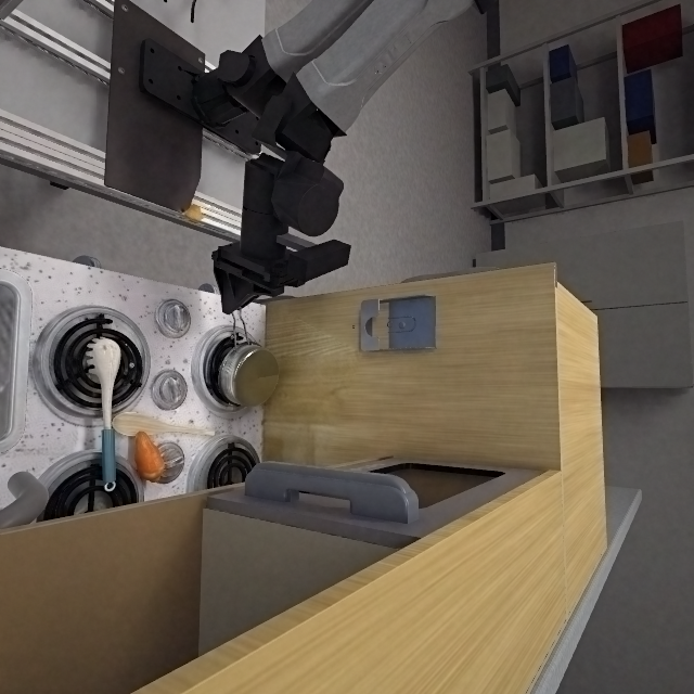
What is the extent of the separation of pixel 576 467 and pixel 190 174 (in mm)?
627

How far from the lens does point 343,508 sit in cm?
35.9

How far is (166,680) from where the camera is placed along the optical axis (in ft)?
0.458

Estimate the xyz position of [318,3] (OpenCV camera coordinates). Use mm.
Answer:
(-32, -383, 545)

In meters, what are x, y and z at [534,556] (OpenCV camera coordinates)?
(0.164, 0.184, 0.428)

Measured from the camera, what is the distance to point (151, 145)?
2.001ft

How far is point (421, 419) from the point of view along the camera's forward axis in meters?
0.632

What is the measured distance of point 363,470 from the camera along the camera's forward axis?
0.538 metres

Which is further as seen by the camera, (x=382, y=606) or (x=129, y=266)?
(x=129, y=266)

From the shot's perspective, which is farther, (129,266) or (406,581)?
(129,266)

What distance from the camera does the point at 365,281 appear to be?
221.3 cm

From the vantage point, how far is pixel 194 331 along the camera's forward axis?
69.0 centimetres

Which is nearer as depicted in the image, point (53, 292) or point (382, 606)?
point (382, 606)

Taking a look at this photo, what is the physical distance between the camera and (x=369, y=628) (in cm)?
21.0

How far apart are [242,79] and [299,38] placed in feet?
0.267

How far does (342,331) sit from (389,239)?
1.788 meters

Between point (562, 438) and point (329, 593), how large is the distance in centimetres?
42.5
